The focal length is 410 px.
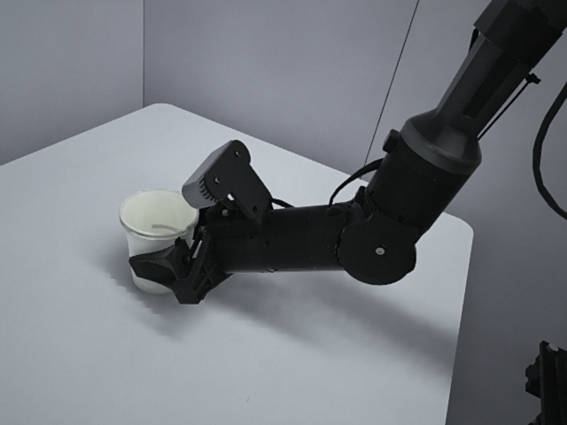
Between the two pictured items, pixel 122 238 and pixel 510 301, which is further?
pixel 510 301

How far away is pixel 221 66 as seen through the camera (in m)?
0.719

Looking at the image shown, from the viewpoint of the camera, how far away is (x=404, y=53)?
58.9cm

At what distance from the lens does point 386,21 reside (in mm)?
579

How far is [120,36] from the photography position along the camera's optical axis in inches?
27.78

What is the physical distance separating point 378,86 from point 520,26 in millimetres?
417

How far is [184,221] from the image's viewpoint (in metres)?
0.428

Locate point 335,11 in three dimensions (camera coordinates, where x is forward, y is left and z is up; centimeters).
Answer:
(60.1, -7.5, 29.1)

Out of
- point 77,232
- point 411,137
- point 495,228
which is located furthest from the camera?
point 495,228

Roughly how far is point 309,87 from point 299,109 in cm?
4.2

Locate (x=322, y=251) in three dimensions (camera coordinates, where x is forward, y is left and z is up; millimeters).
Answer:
(327, -31, -30)

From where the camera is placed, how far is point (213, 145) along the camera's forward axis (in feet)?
2.263

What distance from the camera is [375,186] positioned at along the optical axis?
0.301 m

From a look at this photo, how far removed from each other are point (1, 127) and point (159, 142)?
21.5 cm

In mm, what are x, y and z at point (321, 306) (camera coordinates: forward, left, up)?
(449, -41, -102)

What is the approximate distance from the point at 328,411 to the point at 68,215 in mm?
365

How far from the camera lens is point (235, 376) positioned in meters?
0.366

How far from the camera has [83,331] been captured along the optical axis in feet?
1.229

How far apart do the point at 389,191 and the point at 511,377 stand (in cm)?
67.5

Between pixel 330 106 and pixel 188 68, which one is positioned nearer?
pixel 330 106

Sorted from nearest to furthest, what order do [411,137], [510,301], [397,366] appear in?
[411,137] → [397,366] → [510,301]

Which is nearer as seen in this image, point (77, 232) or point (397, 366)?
point (397, 366)

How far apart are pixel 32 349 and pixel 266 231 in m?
0.224
